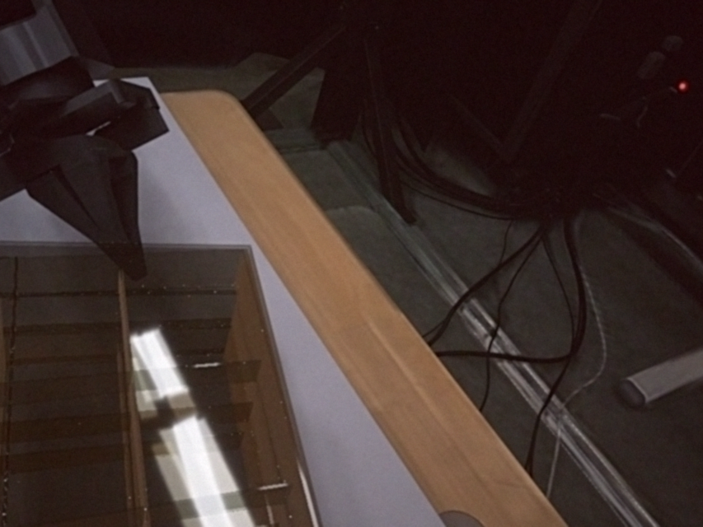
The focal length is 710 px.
| larger camera distance point (435,70) or point (93,206) | point (435,70) |
| larger camera distance point (117,195) or point (649,44) | point (649,44) |
| range to point (399,38) (metres) | 1.75 |
| point (526,48) camera distance (metres) | 1.74 |
| depth to point (445,53) (metres) | 1.61 |
| measured distance point (435,70) to point (117,195) (metres) | 1.32 |
